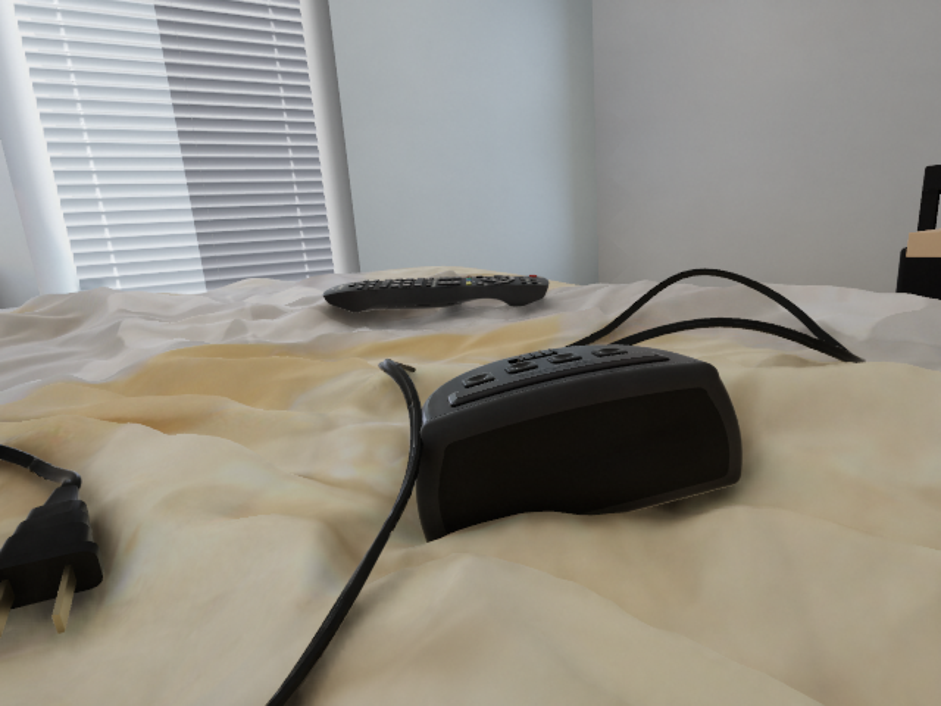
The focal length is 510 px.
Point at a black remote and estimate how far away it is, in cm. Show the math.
Pixel: (510, 291)
Edges: (323, 296), (548, 289)
Size in pixels = sqrt((548 - 323)**2 + (296 - 289)**2) = 225 px
True size ~ 20.1 cm
Depth = focal length * true size / size in pixels = 510 * 20.1 / 225 = 45.6 cm
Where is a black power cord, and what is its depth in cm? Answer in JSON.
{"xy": [40, 565], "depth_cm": 12.8}
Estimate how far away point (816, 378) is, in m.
0.171
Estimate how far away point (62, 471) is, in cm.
17.2
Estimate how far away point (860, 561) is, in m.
0.100
